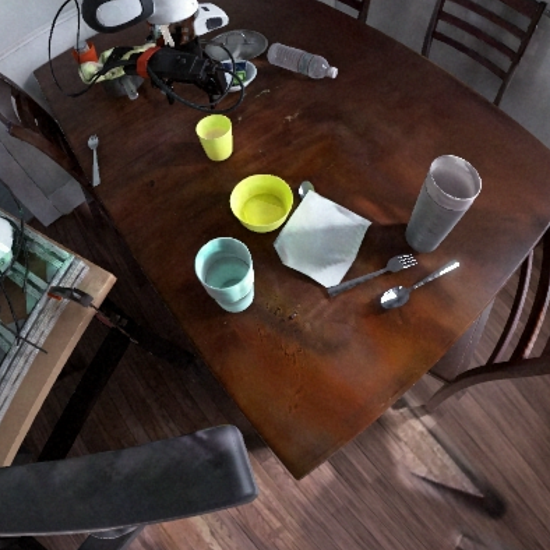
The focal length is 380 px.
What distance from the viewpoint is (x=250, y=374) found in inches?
24.78

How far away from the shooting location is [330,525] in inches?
44.63

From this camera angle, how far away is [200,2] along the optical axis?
1153 millimetres

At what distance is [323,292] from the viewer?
68.3cm

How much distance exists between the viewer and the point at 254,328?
66.2 cm

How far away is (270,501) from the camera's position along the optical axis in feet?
3.871

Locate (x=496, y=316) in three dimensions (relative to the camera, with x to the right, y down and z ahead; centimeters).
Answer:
(93.0, 18.3, 140.6)

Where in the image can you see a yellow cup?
(221, 143)

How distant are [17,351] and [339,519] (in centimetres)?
115.2

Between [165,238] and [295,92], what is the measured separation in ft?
1.661

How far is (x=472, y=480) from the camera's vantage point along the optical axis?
45.43 inches

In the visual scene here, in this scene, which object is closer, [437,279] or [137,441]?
[437,279]

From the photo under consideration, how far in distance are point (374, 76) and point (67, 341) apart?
39.09 inches

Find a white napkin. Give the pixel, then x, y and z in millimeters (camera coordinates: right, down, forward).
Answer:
[337, 232], at (120, -82, 723)

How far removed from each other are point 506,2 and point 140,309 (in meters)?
1.898

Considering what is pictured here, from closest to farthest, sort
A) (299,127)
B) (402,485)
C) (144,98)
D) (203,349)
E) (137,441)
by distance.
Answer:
1. (203,349)
2. (299,127)
3. (144,98)
4. (402,485)
5. (137,441)

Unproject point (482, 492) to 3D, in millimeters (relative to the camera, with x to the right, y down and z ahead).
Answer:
(787, 831, 1131)

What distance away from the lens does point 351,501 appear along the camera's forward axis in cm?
116.6

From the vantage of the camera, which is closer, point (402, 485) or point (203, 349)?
point (203, 349)
